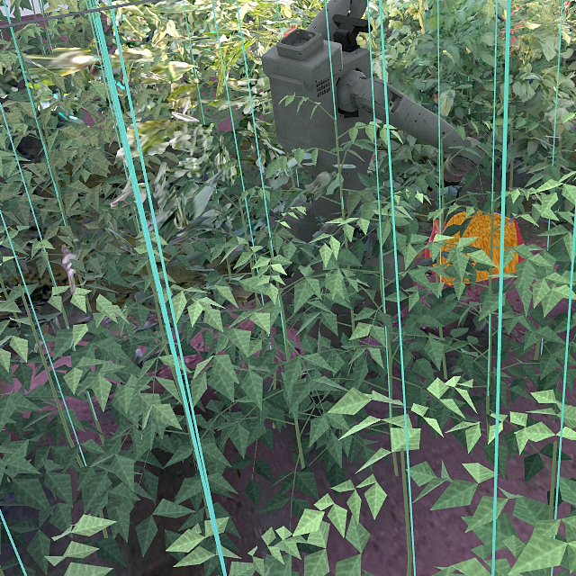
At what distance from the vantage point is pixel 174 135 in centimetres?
391.0

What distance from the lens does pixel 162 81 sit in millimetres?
3858

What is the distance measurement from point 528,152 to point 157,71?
5.553 ft

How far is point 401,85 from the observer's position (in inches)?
159.25

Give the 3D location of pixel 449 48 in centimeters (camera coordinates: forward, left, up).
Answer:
(409.8, -71.3, 105.9)

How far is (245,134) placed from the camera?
4.107 m

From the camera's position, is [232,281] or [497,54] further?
[497,54]

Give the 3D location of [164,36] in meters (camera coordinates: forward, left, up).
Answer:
(4.250, 0.567, 1.152)

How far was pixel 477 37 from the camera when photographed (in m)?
4.158

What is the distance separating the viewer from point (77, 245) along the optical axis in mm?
4034

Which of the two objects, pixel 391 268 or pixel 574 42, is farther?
pixel 574 42

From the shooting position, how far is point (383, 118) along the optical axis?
11.428ft

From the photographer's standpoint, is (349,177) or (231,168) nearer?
(349,177)

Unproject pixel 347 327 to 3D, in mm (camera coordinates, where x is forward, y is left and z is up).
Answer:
(3812, -246, -161)

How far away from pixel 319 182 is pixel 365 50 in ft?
1.904

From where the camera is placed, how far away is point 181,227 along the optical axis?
129.95 inches

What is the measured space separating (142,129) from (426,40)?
4.182 ft

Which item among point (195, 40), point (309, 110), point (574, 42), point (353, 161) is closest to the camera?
point (309, 110)

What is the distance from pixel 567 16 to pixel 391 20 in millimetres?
854

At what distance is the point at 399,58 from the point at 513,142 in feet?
2.160

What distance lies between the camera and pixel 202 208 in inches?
133.89

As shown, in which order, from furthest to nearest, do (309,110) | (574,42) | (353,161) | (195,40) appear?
1. (574,42)
2. (195,40)
3. (353,161)
4. (309,110)

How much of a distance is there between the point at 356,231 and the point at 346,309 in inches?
12.79
